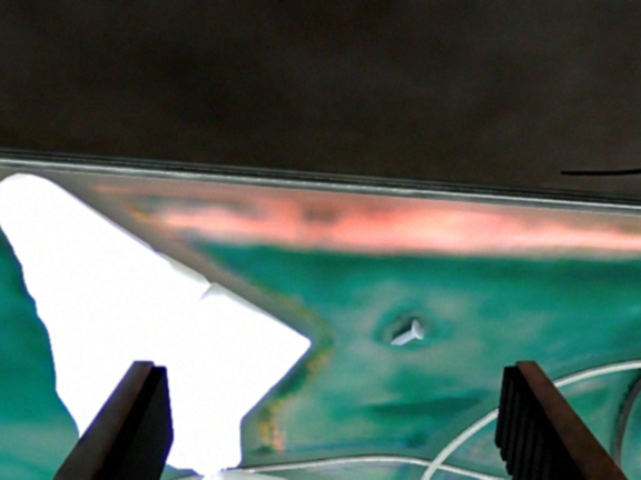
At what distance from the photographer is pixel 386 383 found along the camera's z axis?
0.653 ft

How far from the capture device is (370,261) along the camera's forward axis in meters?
0.170

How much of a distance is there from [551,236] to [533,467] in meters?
0.076

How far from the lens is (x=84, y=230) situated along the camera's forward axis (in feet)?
0.530

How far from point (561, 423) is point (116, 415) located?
0.271ft

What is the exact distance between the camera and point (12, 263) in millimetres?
176

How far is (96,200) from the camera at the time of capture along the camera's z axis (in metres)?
0.162

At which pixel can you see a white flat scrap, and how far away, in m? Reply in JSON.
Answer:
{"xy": [222, 333], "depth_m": 0.175}

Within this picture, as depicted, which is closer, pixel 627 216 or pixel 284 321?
pixel 627 216

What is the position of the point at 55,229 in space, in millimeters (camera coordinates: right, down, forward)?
(-75, -3, 161)

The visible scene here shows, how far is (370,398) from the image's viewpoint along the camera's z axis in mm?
203

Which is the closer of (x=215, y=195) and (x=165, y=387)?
(x=165, y=387)

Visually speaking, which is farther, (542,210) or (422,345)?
(422,345)

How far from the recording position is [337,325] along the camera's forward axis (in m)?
0.185

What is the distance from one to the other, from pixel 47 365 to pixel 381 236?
0.418 feet

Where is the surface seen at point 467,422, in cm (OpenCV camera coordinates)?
(5.4, 6.7, 20.9)

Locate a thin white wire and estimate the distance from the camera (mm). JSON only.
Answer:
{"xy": [316, 463], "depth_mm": 221}

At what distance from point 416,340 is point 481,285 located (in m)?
0.029

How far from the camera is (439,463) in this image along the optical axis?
214 millimetres

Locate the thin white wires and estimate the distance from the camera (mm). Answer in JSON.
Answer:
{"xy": [619, 365], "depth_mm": 186}
